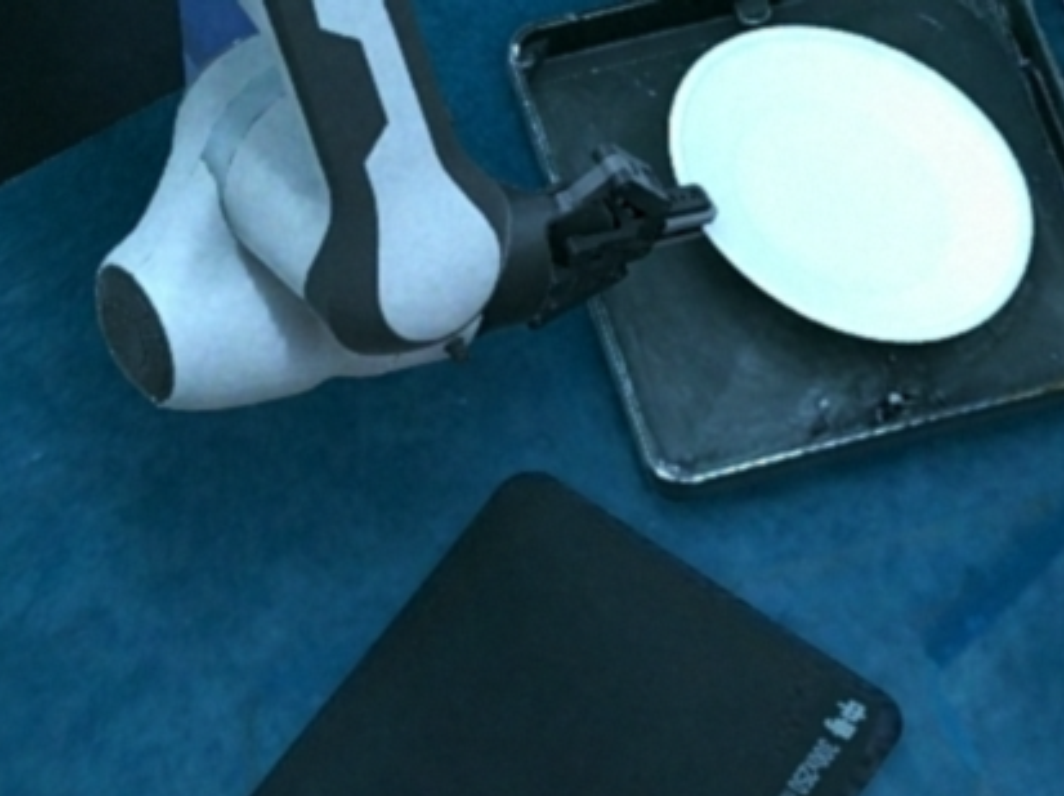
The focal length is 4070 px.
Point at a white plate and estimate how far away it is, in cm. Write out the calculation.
Location: (928, 204)
Edge pixels: (688, 73), (1012, 290)
Apparent size = √((1012 − 688)² + (290 − 73)²) = 390 px
Physical size ≈ 20.7 cm
Depth = focal length × physical size ÷ apparent size = 4070 × 20.7 ÷ 390 = 216.0 cm
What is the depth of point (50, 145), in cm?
244.2
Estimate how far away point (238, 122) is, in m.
1.85
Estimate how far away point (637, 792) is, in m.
2.05
